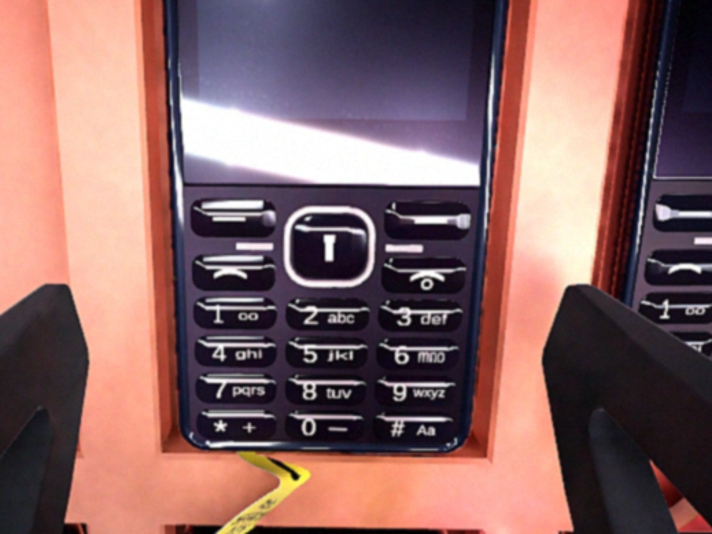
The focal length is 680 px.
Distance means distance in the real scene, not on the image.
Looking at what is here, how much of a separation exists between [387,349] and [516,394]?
2.6 centimetres

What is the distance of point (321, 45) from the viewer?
0.107 meters

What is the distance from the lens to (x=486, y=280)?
13.2 cm

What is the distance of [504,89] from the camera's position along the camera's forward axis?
12.2 centimetres

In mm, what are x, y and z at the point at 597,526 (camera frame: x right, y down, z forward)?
(27, 29, 78)

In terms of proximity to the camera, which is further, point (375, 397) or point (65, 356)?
point (375, 397)

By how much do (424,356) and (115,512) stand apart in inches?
2.63

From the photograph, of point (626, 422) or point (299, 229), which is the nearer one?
point (626, 422)

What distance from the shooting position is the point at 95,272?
114 millimetres

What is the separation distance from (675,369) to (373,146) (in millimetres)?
62

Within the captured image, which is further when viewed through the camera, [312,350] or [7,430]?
[312,350]

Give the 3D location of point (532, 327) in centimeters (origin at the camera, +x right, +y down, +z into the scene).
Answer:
(3.1, 1.1, 12.4)

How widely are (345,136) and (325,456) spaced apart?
0.196 feet

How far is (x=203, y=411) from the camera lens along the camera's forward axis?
122 millimetres

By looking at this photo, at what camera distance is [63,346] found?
78 millimetres

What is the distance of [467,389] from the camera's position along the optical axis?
12.5cm

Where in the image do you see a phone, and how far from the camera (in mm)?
(331, 50), 107 mm

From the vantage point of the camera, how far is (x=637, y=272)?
12.2cm
